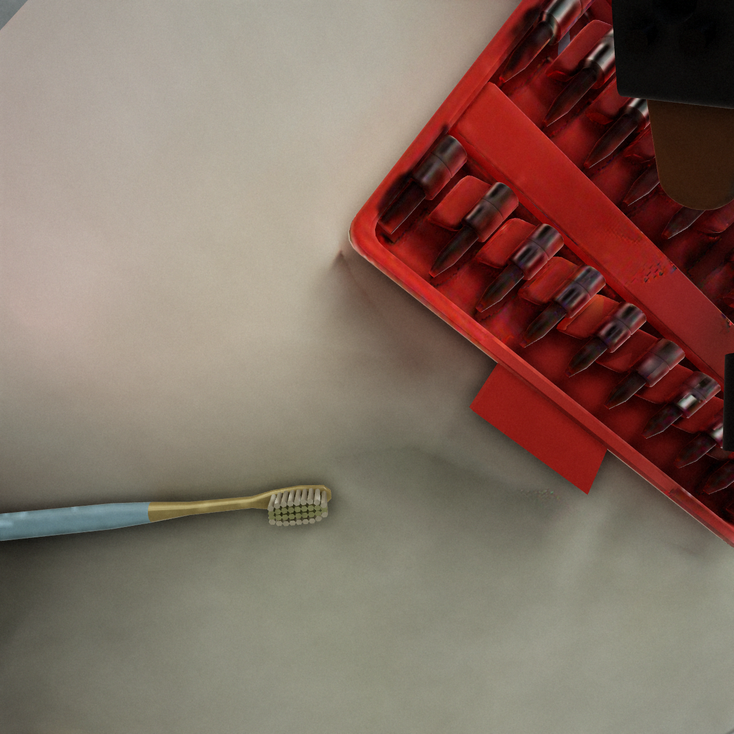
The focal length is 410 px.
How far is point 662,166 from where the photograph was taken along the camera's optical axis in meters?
0.087

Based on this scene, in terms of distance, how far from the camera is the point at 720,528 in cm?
19.2

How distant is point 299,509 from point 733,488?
21.0 centimetres

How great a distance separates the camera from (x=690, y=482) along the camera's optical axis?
19.9 centimetres

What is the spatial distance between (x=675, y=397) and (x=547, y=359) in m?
0.056

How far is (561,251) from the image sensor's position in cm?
16.4

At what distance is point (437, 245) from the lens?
0.159 m

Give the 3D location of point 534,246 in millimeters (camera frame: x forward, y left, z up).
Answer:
(149, -60, 43)

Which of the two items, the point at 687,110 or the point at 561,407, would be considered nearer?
the point at 687,110

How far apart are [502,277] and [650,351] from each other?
7.3 cm

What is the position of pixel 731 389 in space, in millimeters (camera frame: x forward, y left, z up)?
(96, -85, -5)

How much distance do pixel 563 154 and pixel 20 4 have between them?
1.812 feet

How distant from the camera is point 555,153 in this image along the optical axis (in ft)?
0.482

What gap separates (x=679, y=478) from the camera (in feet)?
0.648

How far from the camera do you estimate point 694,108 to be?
0.073m

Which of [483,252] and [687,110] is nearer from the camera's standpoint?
[687,110]
